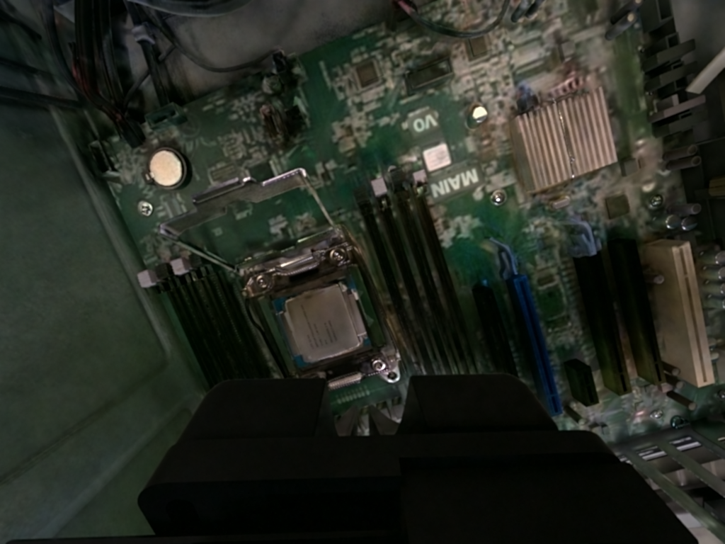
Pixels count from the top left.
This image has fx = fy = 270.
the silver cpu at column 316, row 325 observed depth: 16.0 centimetres
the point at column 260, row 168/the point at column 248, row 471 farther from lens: the point at column 260, row 168
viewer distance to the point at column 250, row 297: 16.5 centimetres
